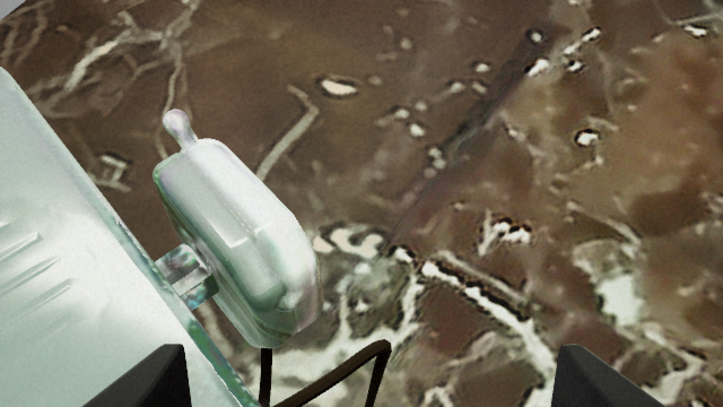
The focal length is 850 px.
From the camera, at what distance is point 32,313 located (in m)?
0.158

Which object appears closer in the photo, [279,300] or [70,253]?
[70,253]

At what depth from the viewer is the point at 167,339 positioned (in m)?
0.158

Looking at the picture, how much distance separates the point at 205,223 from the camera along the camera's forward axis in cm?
18.7

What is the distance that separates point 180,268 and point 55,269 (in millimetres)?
46

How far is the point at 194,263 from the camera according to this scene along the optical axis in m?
0.207

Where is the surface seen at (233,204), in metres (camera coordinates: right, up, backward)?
(-0.029, 0.000, -0.189)

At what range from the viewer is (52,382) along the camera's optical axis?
0.501 ft

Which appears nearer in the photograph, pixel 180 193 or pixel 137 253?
pixel 137 253

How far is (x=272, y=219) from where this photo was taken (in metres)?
0.188

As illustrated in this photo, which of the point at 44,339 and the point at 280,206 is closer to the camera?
the point at 44,339

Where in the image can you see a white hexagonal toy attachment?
[212, 183]

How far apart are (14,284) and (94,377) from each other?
0.025m

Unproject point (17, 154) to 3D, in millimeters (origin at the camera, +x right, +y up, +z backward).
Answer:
(-70, 10, -173)

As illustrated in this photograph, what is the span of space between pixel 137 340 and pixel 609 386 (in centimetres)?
9.2

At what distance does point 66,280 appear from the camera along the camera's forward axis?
0.161m

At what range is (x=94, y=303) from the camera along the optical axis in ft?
0.524
